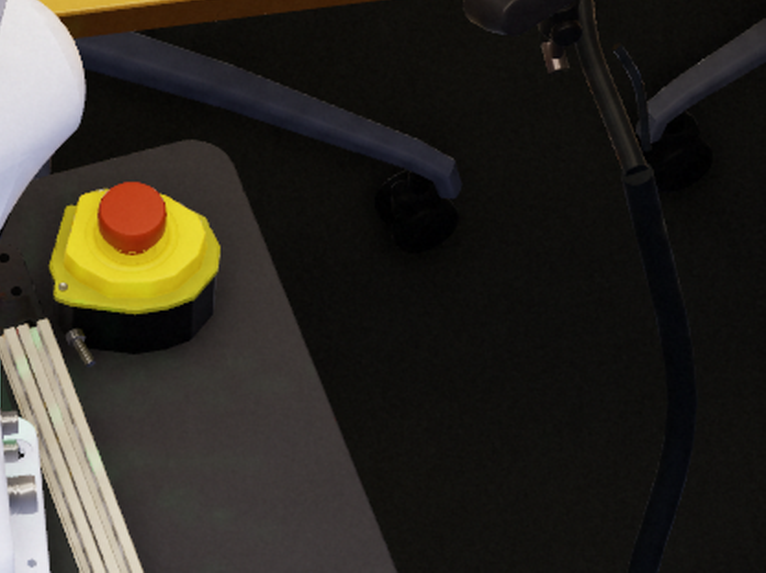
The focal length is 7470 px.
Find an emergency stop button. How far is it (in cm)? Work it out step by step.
Location: (111, 254)
Opposite edges: (51, 259), (216, 277)
Apparent span = sqrt((216 - 51)^2 + (277 - 259)^2) = 166 px
True span: about 9.9 cm
Depth = focal length * true span / apparent span = 7470 * 9.9 / 166 = 445.5 cm
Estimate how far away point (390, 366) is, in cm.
564.9
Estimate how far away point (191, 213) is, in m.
4.479
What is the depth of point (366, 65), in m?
5.811
